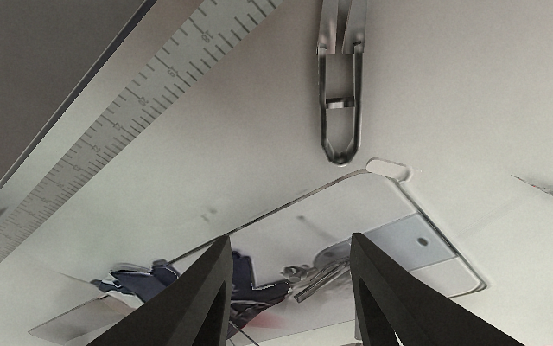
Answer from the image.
### Estimate how far from the lens the thread snips @ x=324, y=45 is. Say it as you would aloud.
Fourteen centimetres

### Need to know if the spot at x=476, y=95 is further from the camera than the spot at x=285, y=323. (yes/no)
No

### Which is the more faraway one, the spot at x=421, y=110 or the spot at x=505, y=9?
The spot at x=421, y=110

### Calculate the distance from the thread snips @ x=324, y=45 to the spot at x=505, y=9. Say it as you would aloud.
Seven centimetres

### Which one is farther, camera-wise: the spot at x=182, y=99 or the spot at x=314, y=207?
The spot at x=314, y=207

### From this vantage point, how far off is the spot at x=94, y=83? Say it as you would aloud.
Sixteen centimetres

### Q: distance between the spot at x=476, y=95 and the spot at x=94, y=83? Say it as you would aloud.
Eighteen centimetres

